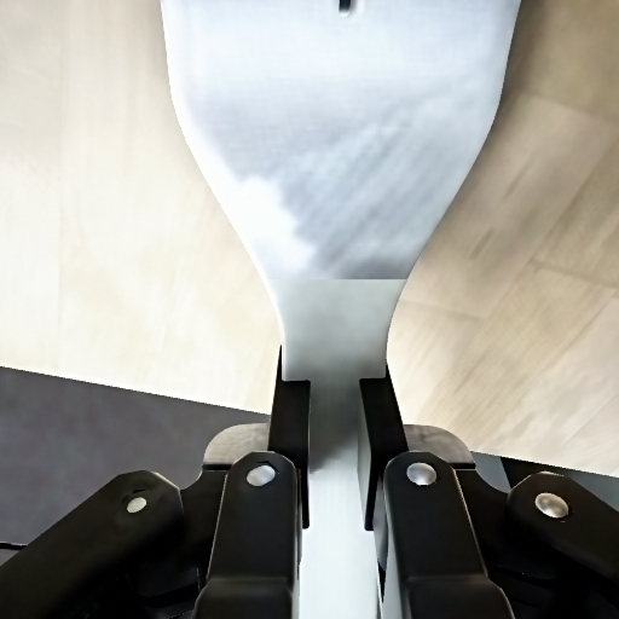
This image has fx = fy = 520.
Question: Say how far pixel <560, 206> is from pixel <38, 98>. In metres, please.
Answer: 0.140 m

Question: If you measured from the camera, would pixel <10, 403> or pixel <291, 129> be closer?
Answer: Pixel <291, 129>

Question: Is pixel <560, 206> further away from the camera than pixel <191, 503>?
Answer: Yes

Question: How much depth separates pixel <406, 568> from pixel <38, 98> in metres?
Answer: 0.056 m

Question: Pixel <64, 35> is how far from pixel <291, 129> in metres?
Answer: 0.061 m

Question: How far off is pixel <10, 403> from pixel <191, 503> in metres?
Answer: 0.388 m

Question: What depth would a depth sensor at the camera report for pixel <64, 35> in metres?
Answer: 0.116 m

